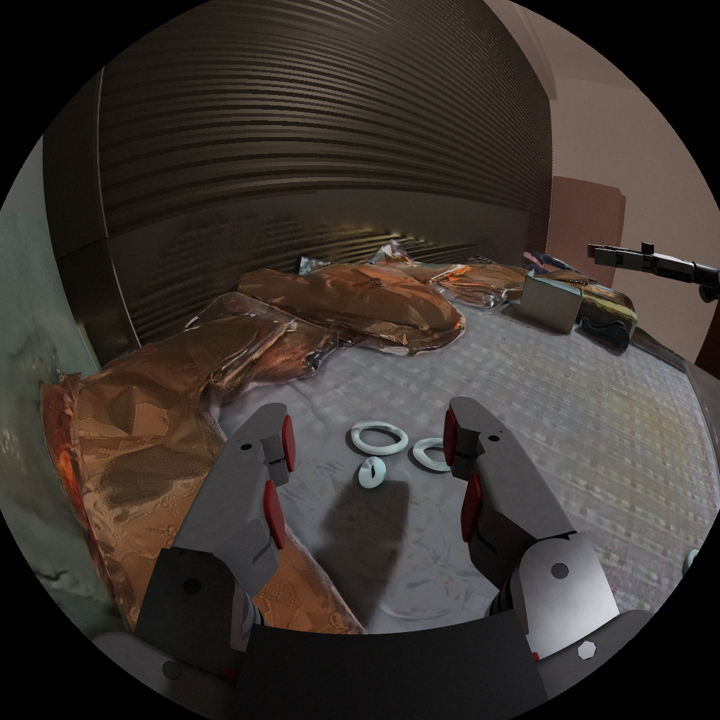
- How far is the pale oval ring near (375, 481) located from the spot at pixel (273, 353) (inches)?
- 7.9 in
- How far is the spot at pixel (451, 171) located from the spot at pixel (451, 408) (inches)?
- 41.1 in
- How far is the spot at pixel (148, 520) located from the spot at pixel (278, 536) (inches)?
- 5.7 in
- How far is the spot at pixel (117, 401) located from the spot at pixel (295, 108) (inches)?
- 25.0 in
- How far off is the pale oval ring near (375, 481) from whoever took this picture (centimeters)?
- 19.2 cm
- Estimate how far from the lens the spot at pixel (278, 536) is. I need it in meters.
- 0.089 m
